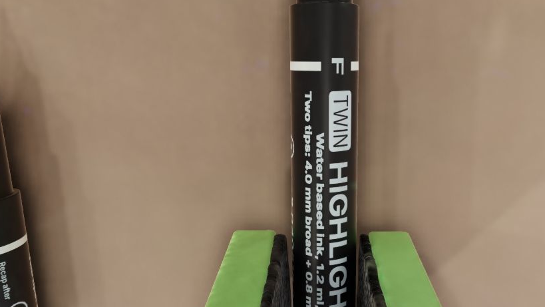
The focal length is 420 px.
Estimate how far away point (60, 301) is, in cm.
8.5
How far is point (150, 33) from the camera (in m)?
0.079
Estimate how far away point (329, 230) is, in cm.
6.2
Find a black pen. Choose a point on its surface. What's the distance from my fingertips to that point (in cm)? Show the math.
Where the fingertips would meet: pixel (323, 291), depth ≈ 7.4 cm
Black pen: pixel (317, 168), depth ≈ 6.1 cm
Forward = object depth - fingertip depth = 6.1 - 7.4 = -1.3 cm
Right of the fingertips ≈ -0.1 cm
Down from the fingertips ≈ -2.3 cm
Straight-line distance = sqrt(forward^2 + right^2 + down^2) = sqrt((-1.3)^2 + (-0.1)^2 + (-2.3)^2) = 2.6 cm
